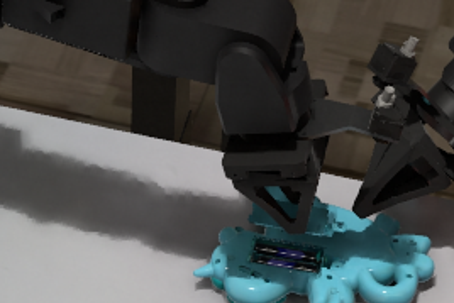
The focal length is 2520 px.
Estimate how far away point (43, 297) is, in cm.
200.8
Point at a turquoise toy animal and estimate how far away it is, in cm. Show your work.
Position in the image: (261, 285)
Edges: (220, 243), (431, 276)
Span in the image = sqrt((431 - 220)**2 + (276 - 243)**2) = 214 px
Actual span ~ 17.2 cm
Depth = focal length * actual span / span in the image = 2520 * 17.2 / 214 = 202.5 cm
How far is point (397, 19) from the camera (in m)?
3.74
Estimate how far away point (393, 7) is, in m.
3.76
